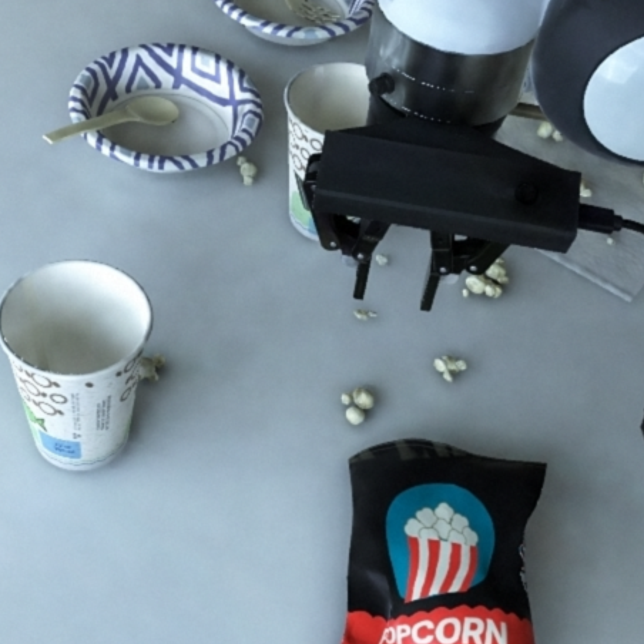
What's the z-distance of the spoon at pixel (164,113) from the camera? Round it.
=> 0.97 metres or so.
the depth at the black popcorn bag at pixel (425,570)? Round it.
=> Somewhere near 0.68 metres.
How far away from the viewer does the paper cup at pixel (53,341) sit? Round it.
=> It's roughly 0.74 metres from the lens.
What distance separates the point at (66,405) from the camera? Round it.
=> Looks like 0.68 metres.
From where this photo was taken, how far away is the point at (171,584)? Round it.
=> Approximately 0.70 metres.
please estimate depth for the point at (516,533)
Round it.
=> It's 0.69 metres away.
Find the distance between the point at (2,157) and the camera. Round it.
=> That's 0.92 metres.
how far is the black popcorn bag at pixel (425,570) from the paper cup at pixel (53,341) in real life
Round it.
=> It's about 0.27 metres.
